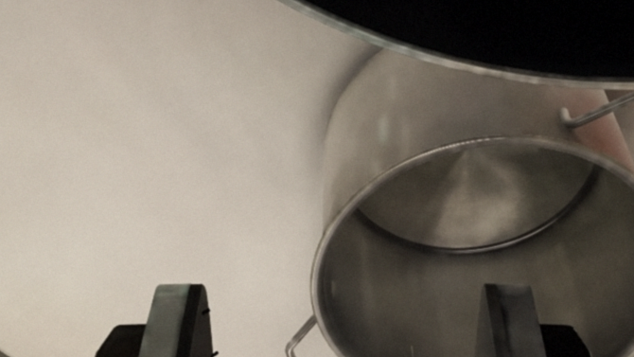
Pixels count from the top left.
<question>Which one is farther, camera-wise: pixel [467, 131] or pixel [176, 93]?
Options: pixel [467, 131] | pixel [176, 93]</question>
<answer>pixel [176, 93]</answer>
<question>Distance, pixel [308, 113] to pixel [176, 93]?
Options: 4 centimetres | 8 centimetres</question>
<answer>4 centimetres</answer>
<question>please estimate depth for pixel [473, 325]
Options: 5 centimetres | 32 centimetres | 17 centimetres | 9 centimetres</question>
<answer>32 centimetres</answer>
<question>I'd like the distance from the camera to pixel [626, 125].
Options: 32 centimetres | 20 centimetres</question>
<answer>32 centimetres</answer>
